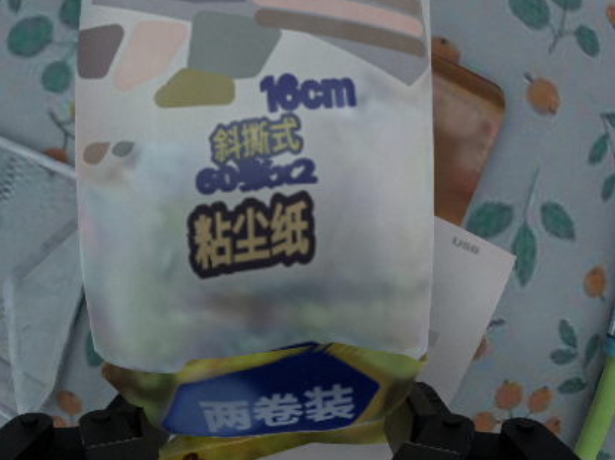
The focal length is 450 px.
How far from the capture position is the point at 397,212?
0.338 ft

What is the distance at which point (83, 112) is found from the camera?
100 mm

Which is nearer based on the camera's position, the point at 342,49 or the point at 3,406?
the point at 342,49

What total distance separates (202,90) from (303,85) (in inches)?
0.92

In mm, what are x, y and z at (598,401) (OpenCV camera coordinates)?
(209, 115, 257)

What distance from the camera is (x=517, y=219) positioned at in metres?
0.261

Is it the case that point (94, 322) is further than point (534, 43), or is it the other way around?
point (534, 43)

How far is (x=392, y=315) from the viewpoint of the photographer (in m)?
0.104

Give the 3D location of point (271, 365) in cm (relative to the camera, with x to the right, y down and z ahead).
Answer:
(-0.8, 3.2, 10.1)

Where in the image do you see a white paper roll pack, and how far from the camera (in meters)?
(224, 143), 0.100 meters

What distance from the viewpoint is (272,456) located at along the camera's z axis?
0.177 meters

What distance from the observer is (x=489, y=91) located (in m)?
0.250

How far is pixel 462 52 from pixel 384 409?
8.89 inches

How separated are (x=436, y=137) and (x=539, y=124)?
0.077 m

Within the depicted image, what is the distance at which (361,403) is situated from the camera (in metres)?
0.106

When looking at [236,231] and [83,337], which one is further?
[83,337]

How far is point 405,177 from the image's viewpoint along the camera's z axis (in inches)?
4.05

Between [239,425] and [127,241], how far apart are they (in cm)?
5.5
